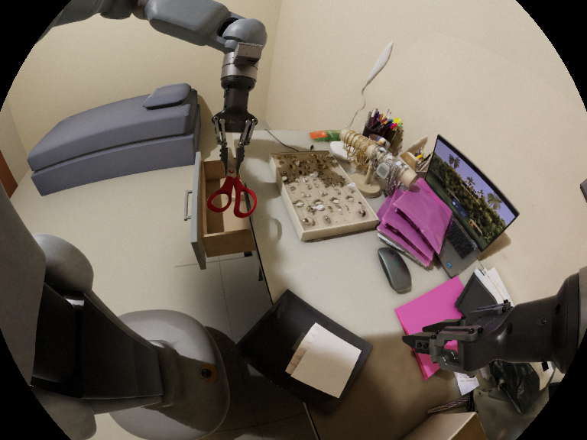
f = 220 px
Distance of the spot at pixel <78, 260> from the lens? In centimetres, please. Just the number.
19.1

If you measured straight from the pink parcel at <429, 209> to the spot at pixel <78, 260> with a ruler, what would you get? In centimetres, please. Just the number.
68.4

What is the depth value of the pink parcel at <429, 209>? In centimetres, please. Just the number.
44.5

What's the length of the vector from the spot at pixel <215, 378> to the white paper card at <325, 360>? In centimetres, please. Just the number.
55.3

How far off is the dark grey computer mouse at <402, 279> from the red scissors at <231, 173>? In centimetres, please. Just the number.
39.9

What is the direct line distance between the spot at pixel <452, 106> and the spot at pixel <370, 188>? In centimetres, please. Just the number.
43.6

